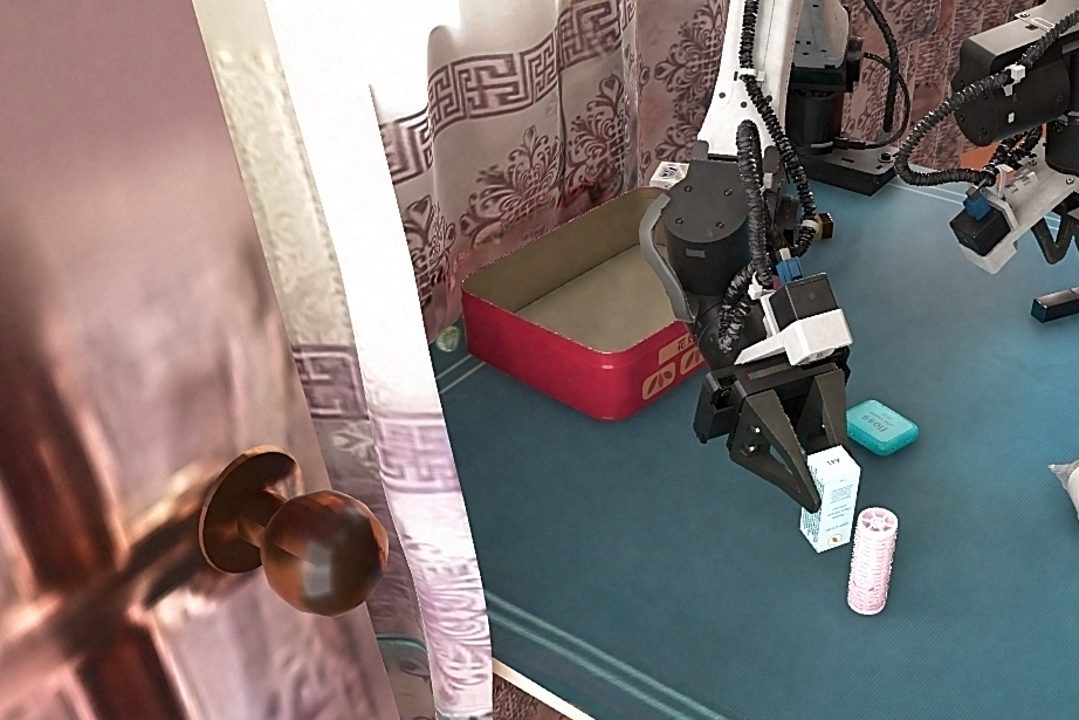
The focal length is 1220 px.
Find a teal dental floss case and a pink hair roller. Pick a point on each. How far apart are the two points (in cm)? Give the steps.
Teal dental floss case: at (885, 431), depth ≈ 91.7 cm
Pink hair roller: at (874, 539), depth ≈ 74.4 cm
Difference in the image plane ≈ 8.3 cm
Depth difference = 91.7 - 74.4 = 17.3 cm
Straight-line distance = √(difference in the image plane² + depth difference²) = √(8.3² + 17.3²) = 19.2 cm
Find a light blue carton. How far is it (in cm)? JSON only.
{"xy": [837, 481], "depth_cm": 75.2}
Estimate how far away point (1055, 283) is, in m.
1.103
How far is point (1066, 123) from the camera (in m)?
0.881
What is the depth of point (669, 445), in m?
0.933
